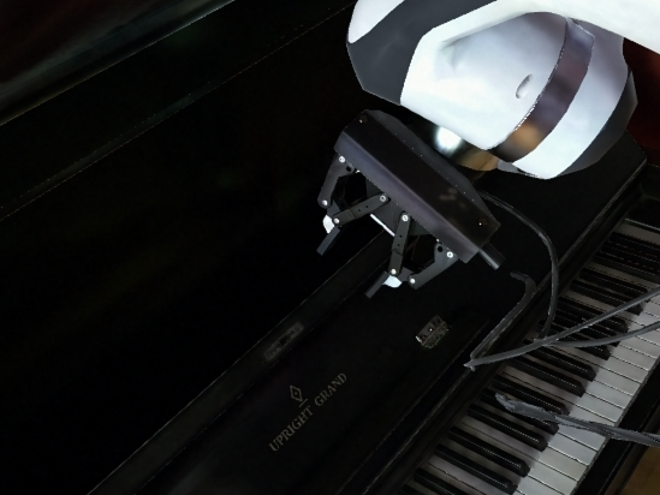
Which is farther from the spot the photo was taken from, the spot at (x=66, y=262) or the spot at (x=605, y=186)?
The spot at (x=605, y=186).
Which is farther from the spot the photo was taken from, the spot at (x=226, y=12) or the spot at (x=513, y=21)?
The spot at (x=226, y=12).
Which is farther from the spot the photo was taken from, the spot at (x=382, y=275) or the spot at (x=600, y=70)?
The spot at (x=382, y=275).
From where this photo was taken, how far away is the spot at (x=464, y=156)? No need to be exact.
Approximately 25 inches.
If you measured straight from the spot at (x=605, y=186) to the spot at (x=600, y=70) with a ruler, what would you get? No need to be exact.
Approximately 27 inches.
